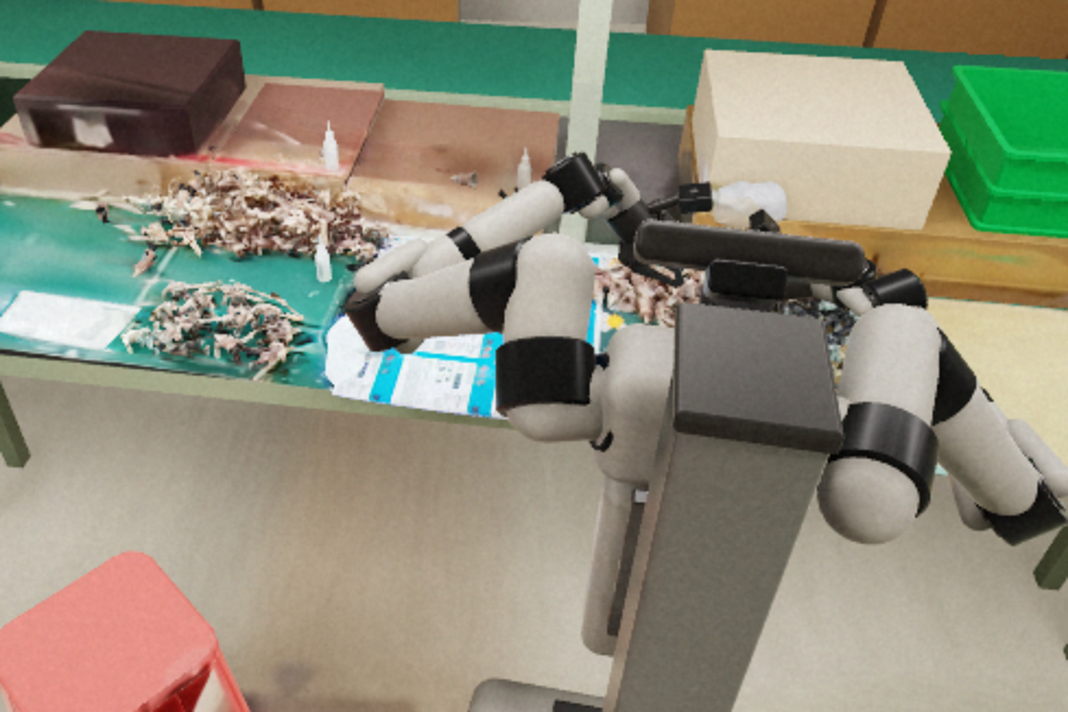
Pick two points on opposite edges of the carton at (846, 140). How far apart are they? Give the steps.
True size ≈ 41.3 cm
Edges: (692, 129), (949, 149)
Apparent size = √((949 − 692)² + (149 − 129)²) = 258 px
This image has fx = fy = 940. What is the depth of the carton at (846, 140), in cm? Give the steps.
Distance = focal length × true size / apparent size = 940 × 41.3 / 258 = 150.5 cm
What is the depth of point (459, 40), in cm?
228.8
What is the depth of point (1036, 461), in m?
1.01
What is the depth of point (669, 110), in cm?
201.5
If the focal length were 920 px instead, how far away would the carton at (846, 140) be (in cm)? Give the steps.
Distance = focal length × true size / apparent size = 920 × 41.3 / 258 = 147.3 cm
